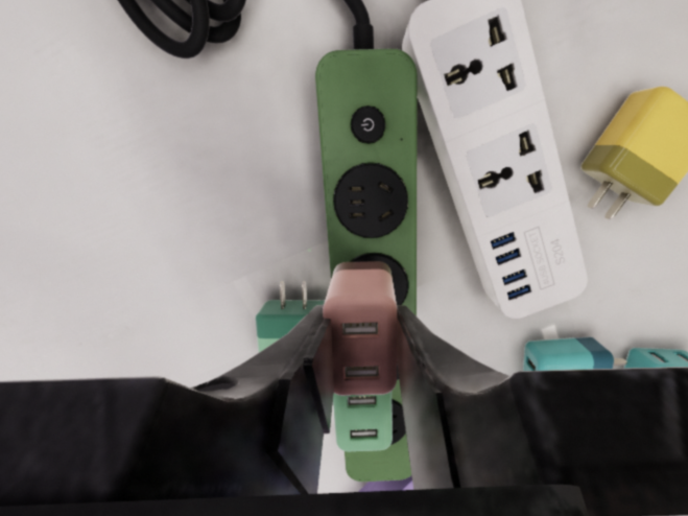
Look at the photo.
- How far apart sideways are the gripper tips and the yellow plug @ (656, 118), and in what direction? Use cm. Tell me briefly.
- Around 14.3cm right.
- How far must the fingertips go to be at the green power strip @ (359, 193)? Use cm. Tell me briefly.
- I estimate 5.8cm.
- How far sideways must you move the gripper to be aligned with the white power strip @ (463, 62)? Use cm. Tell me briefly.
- Around 4.7cm right.
